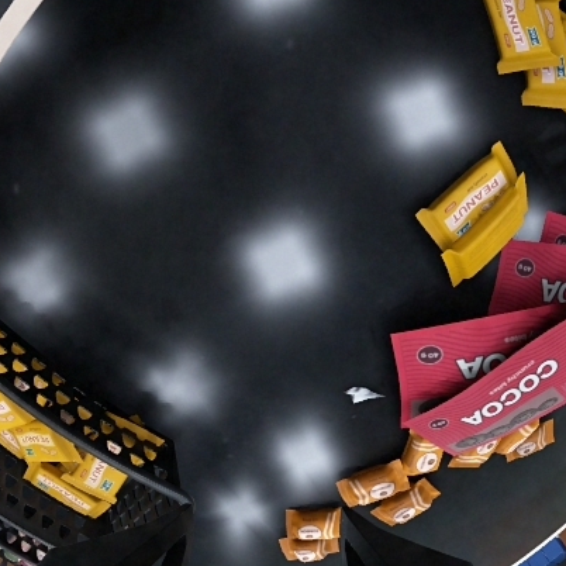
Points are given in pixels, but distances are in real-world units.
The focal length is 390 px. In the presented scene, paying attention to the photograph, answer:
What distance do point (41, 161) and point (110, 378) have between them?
14.5 centimetres

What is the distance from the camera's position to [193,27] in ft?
0.55

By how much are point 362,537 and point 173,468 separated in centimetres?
16.6

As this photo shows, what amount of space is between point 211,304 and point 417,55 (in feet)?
0.62

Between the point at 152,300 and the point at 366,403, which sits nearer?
the point at 152,300

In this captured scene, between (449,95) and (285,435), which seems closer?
(449,95)

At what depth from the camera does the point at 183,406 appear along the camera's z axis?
9.88 inches

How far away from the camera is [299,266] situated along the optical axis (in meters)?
0.22

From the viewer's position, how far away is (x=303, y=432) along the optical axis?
270mm

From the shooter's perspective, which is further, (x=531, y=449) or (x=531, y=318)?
(x=531, y=449)

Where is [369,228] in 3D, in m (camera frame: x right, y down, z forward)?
(0.050, -0.031, 0.218)

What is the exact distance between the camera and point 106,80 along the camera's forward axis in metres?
0.17

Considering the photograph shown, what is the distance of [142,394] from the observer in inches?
9.65

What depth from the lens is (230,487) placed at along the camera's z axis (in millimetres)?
287

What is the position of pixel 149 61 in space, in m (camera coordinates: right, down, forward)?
(-0.071, -0.115, 0.172)

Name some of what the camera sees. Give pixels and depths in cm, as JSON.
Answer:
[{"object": "red pouch", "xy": [562, 362], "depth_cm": 20.2}, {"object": "yellow packet", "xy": [514, 30], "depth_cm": 16.7}, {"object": "orange snack", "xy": [296, 520], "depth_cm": 29.5}]

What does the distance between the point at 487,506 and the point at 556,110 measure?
1.340ft

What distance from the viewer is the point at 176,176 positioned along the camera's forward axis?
0.644 ft
